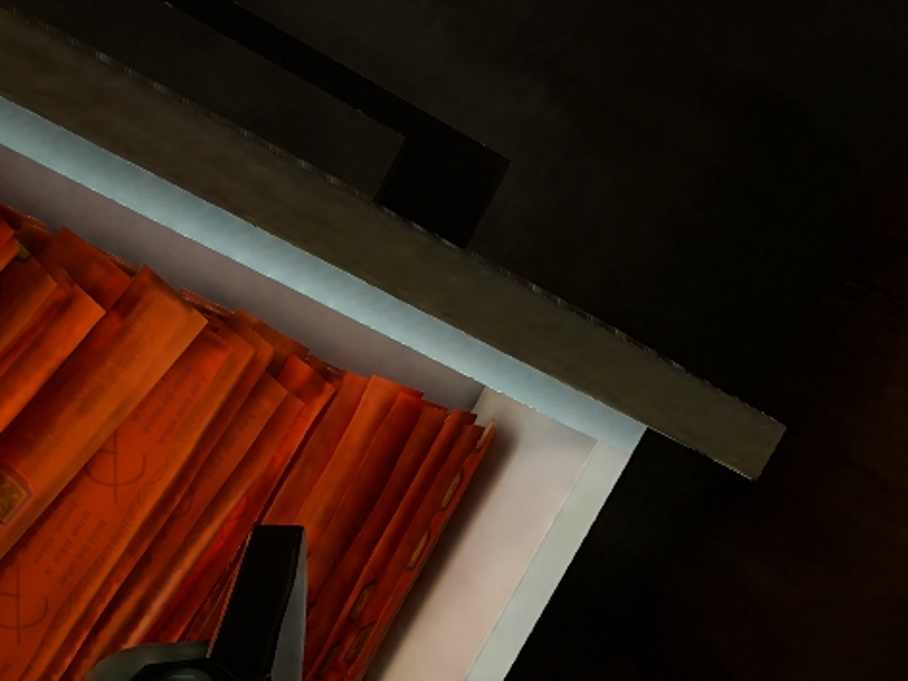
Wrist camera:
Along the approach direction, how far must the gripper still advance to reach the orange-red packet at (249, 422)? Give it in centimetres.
23.9cm

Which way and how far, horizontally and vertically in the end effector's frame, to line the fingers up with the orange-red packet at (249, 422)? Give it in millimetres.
83mm to the left, 59mm down

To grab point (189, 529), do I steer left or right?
Left

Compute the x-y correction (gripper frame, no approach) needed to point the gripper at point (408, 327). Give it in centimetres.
2.9cm to the left, 1.5cm down

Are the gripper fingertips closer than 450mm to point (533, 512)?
Yep

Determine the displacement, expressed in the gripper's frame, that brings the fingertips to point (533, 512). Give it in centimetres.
1.2cm to the right, 8.3cm down, 21.9cm forward

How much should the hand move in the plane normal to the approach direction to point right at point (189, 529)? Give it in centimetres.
10.3cm to the left, 9.5cm down

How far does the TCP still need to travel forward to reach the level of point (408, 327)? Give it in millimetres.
196mm

